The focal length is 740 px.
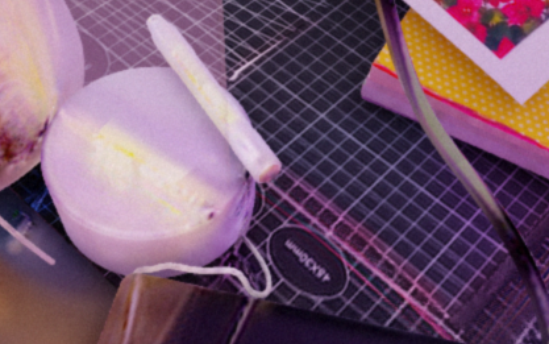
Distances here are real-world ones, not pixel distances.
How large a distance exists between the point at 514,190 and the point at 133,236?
19.9 cm

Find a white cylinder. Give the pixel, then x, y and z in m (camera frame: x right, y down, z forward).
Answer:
[263,169], at (-0.004, -0.001, 0.321)

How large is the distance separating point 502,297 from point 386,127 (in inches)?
4.47

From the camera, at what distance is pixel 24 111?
0.34m

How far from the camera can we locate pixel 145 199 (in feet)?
1.07

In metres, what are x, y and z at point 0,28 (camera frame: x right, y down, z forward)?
(-0.112, -0.059, 0.313)

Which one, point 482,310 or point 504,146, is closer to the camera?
point 482,310

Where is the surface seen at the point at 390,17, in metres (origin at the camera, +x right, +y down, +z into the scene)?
(0.032, -0.042, 0.200)

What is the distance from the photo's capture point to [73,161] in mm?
336

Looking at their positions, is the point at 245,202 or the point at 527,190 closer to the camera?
the point at 245,202

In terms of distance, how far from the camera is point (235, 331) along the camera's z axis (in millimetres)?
300

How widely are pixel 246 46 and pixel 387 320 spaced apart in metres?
0.19

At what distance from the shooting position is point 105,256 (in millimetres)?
338

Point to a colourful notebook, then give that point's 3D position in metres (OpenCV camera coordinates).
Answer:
[507, 145], at (0.122, -0.014, 0.378)

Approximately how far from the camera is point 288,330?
30.0 cm

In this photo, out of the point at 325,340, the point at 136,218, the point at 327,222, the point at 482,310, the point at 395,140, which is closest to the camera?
the point at 325,340

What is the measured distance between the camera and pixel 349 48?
1.440ft

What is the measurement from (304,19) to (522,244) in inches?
11.33

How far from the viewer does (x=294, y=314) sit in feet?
1.00
